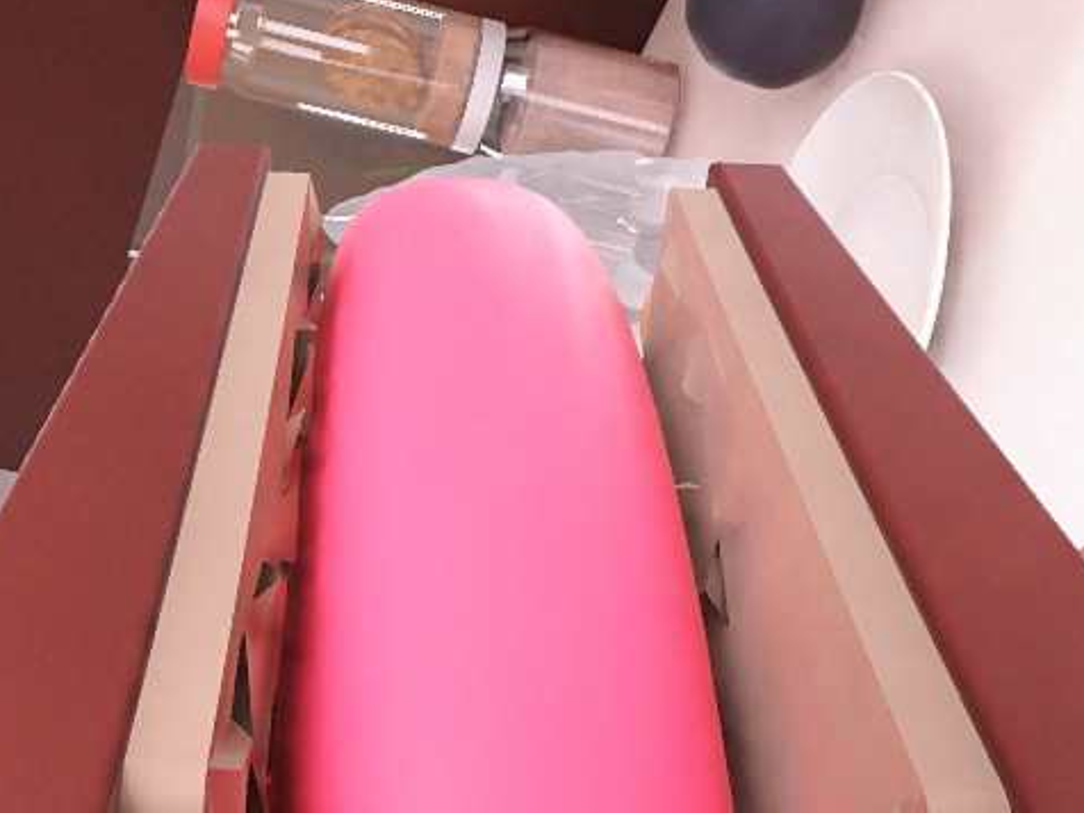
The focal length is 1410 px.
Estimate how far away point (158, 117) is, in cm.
122.5
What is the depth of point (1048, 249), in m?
0.456
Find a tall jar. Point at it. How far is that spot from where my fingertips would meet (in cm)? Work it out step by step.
Where the fingertips would meet: at (474, 377), depth ≈ 7.2 cm
Tall jar: at (379, 74), depth ≈ 91.2 cm
Forward = object depth - fingertip depth = 91.2 - 7.2 = 84.0 cm
Right of the fingertips ≈ -0.6 cm
Down from the fingertips ≈ -18.5 cm
Total distance = sqrt(forward^2 + right^2 + down^2) = sqrt(84.0^2 + (-0.6)^2 + (-18.5)^2) = 86.0 cm
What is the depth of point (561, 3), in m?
1.058
